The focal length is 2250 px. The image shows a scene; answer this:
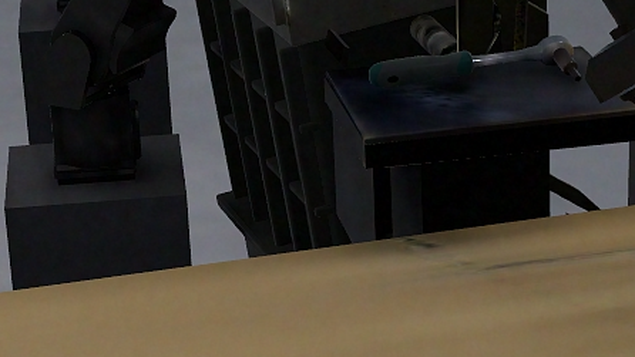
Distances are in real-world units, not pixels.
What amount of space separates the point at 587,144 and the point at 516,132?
5.5cm

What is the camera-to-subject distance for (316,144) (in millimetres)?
2008

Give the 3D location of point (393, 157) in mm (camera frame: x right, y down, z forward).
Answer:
(55, -15, 1621)

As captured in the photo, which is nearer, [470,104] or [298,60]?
[470,104]

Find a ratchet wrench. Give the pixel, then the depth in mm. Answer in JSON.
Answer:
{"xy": [378, 77], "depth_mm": 1696}

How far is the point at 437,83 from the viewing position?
5.633ft

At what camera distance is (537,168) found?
5.566 ft

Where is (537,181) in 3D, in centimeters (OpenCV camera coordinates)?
(16.6, 0.2, 170.0)

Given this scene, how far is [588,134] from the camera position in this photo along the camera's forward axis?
1642 millimetres

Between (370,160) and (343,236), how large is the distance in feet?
1.39

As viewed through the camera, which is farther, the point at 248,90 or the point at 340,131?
the point at 248,90

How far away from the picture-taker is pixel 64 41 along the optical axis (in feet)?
5.58

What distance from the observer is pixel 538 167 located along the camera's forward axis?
1696 mm

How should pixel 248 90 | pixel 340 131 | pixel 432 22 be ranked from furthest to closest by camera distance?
1. pixel 248 90
2. pixel 432 22
3. pixel 340 131

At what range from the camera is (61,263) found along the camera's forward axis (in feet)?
5.68

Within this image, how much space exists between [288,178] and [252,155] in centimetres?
16.4

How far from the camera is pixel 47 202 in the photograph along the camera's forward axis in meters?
1.72

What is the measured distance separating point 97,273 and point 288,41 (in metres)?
0.34
